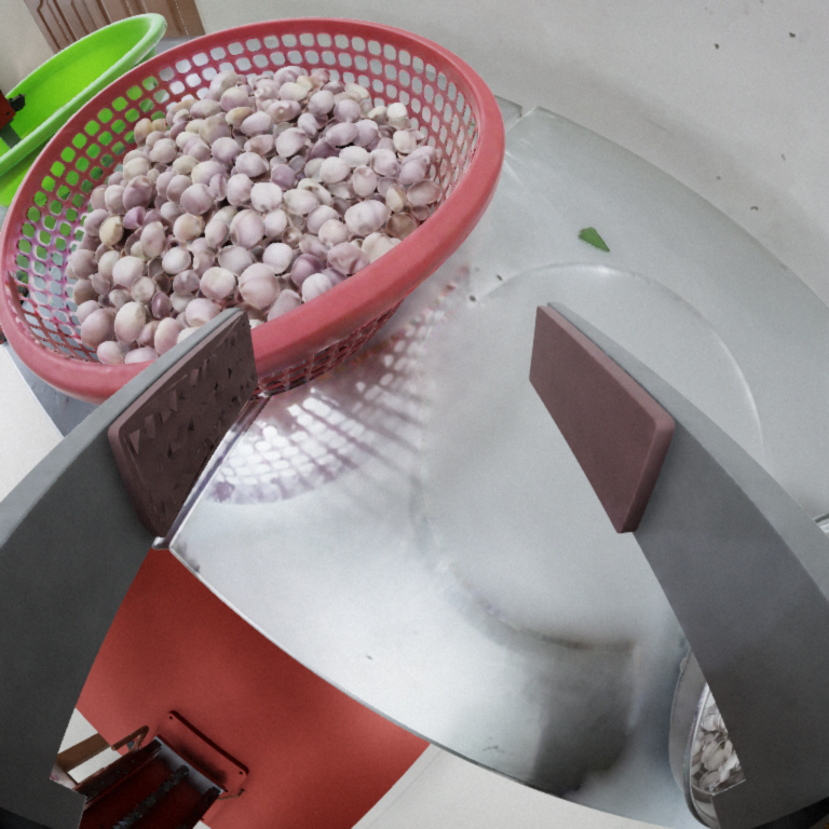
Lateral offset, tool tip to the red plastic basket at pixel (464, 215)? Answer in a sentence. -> The arm's lateral step to align the jaws with the red plastic basket at pixel (464, 215) is 3.3 cm right.
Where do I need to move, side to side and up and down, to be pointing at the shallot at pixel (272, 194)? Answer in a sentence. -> To center the shallot at pixel (272, 194) on the tool axis, the gripper moves 8.7 cm left and 4.1 cm up.
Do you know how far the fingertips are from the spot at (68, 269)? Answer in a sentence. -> The straight-line distance between the gripper tips and the spot at (68, 269) is 32.8 cm.
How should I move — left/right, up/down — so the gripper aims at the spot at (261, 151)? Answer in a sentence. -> The planar move that aligns the end effector with the spot at (261, 151) is 10.3 cm left and 7.8 cm up.
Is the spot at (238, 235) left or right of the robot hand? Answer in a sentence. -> Aligning the TCP with the spot at (238, 235) requires a shift to the left.
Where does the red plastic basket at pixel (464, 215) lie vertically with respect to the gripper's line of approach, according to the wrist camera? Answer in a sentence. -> The TCP, moving up or down in the tool frame to center on the red plastic basket at pixel (464, 215), needs to go 2.5 cm up.
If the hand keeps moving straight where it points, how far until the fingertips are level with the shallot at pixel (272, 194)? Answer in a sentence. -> Only counting the approach direction, the shallot at pixel (272, 194) is forward of the fingertip plane by 20.3 cm.
